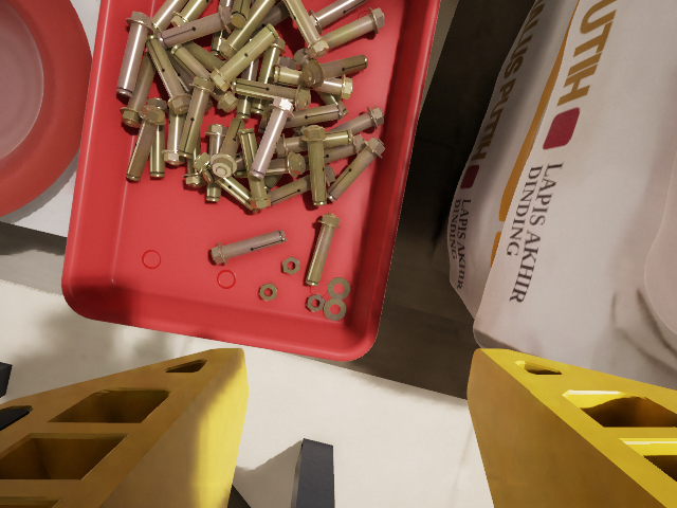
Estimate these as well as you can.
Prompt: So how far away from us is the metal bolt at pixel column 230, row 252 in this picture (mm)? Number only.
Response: 326

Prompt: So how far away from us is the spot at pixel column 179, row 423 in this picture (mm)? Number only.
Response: 52

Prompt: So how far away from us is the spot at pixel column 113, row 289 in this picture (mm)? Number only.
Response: 335

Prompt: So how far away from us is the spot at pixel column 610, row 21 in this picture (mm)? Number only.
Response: 223

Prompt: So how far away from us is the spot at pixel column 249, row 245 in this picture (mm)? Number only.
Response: 327

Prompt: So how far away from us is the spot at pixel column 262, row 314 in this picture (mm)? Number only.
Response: 340

